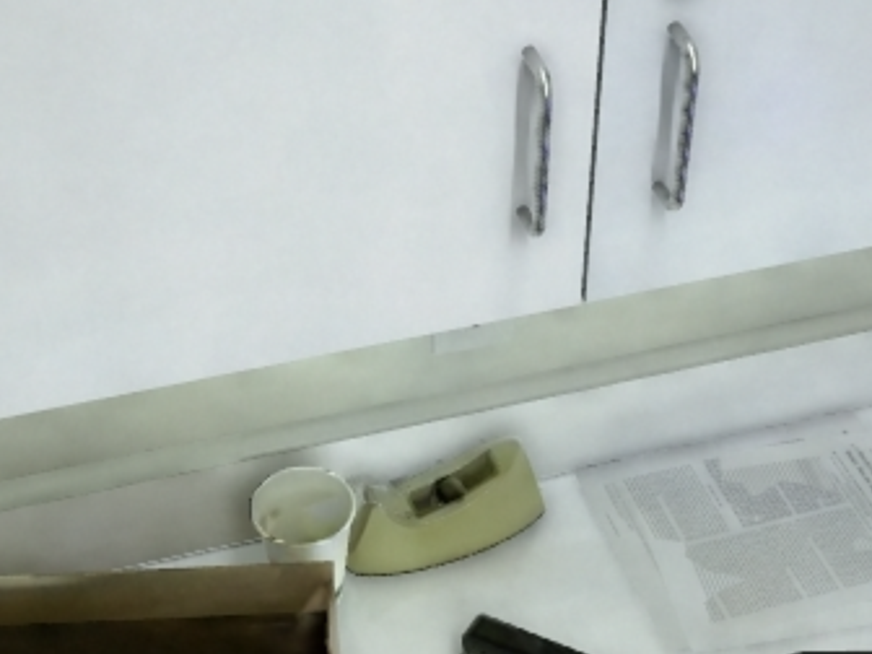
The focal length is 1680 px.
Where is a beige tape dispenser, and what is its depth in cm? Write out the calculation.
Location: (471, 528)
Endpoints: (424, 472), (454, 560)
Size in pixels = √((454 - 424)² + (560 - 472)²) = 93 px
True size ≈ 8.0 cm
Depth = focal length × true size / size in pixels = 1680 × 8.0 / 93 = 144.5 cm
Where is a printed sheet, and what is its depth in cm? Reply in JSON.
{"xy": [689, 580], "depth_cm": 143.0}
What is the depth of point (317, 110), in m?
0.851
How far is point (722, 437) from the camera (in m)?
1.558
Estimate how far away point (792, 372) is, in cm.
152.9
